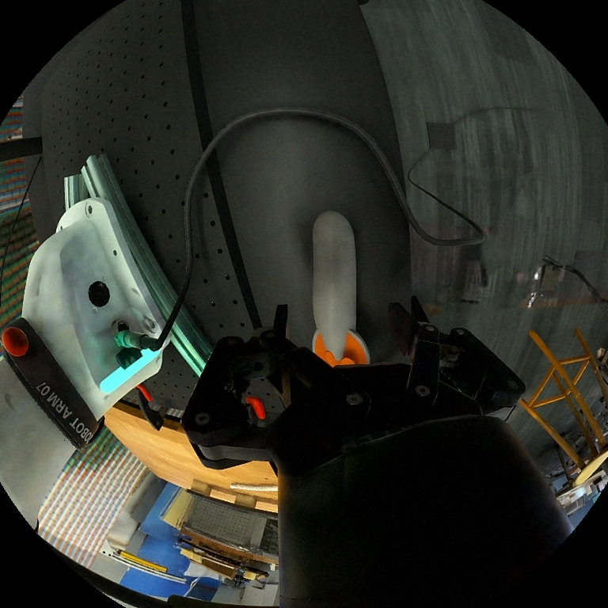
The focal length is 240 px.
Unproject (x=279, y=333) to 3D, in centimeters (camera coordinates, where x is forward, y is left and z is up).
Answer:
(11.9, 1.2, -1.5)

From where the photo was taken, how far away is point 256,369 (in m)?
0.117

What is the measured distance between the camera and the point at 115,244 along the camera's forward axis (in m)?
0.166

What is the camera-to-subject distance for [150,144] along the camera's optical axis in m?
0.159

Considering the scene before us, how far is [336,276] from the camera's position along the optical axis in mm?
166

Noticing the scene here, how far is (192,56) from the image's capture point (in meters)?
0.119

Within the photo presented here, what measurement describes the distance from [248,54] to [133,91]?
4.82 inches

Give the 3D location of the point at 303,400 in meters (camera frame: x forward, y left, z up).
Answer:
(0.081, 0.000, -0.034)

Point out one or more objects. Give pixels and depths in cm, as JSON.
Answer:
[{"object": "controller", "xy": [330, 271], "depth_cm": 16.5}, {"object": "stool", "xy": [563, 374], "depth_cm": 63.7}]

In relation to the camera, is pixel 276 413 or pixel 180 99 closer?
pixel 180 99

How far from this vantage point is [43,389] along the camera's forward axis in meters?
0.096

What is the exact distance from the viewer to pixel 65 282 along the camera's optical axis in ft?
0.418

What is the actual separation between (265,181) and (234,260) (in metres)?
0.073

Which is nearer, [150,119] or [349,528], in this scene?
[349,528]

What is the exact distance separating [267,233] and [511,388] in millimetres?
201

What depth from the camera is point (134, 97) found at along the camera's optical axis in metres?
0.134

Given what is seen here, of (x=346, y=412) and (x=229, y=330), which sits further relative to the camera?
(x=229, y=330)
